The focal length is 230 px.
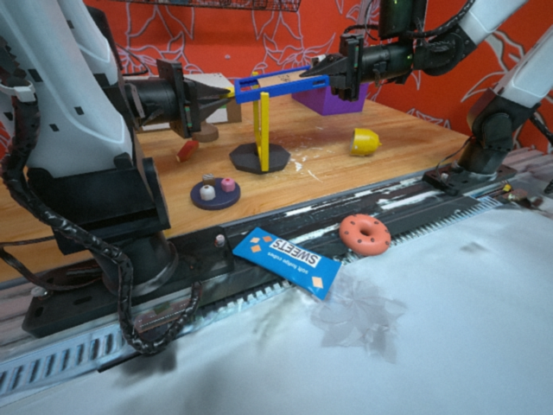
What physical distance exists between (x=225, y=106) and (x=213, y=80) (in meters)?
0.135

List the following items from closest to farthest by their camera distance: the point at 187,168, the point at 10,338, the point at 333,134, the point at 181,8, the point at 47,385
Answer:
the point at 47,385, the point at 10,338, the point at 187,168, the point at 333,134, the point at 181,8

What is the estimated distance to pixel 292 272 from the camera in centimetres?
26.3

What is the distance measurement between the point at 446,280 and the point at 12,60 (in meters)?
0.401

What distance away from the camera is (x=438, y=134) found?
66.1 centimetres

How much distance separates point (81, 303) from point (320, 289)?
24.4 centimetres

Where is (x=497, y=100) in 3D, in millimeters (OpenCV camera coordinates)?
(361, -174, 375)

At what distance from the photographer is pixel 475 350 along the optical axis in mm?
216

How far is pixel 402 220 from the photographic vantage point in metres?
0.357

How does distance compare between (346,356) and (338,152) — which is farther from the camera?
(338,152)

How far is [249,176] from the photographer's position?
450 millimetres

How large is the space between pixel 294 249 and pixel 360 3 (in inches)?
44.56

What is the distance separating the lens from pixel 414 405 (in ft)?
0.601

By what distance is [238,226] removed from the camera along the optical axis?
0.345m

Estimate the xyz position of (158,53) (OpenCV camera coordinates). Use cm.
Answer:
(-39.4, -51.5, 76.6)

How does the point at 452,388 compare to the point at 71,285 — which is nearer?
the point at 452,388

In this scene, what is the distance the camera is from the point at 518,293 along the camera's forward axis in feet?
0.868
